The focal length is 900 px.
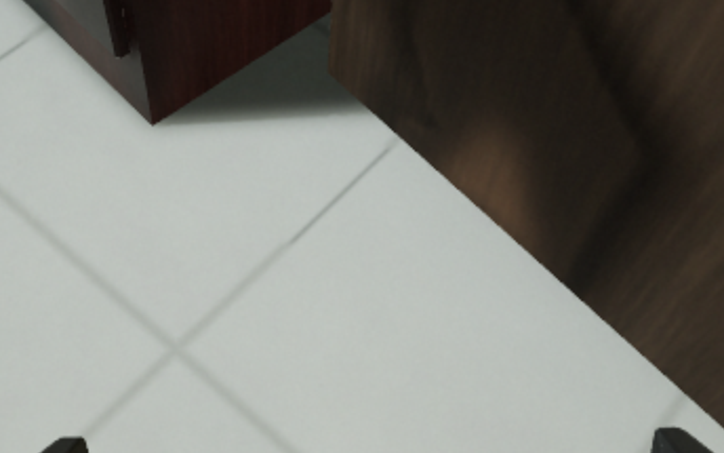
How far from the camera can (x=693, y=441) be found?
0.331 ft

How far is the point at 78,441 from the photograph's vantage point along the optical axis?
0.347 ft

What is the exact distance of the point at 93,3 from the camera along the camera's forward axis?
2.204 feet

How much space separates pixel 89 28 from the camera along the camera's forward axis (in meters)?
0.713
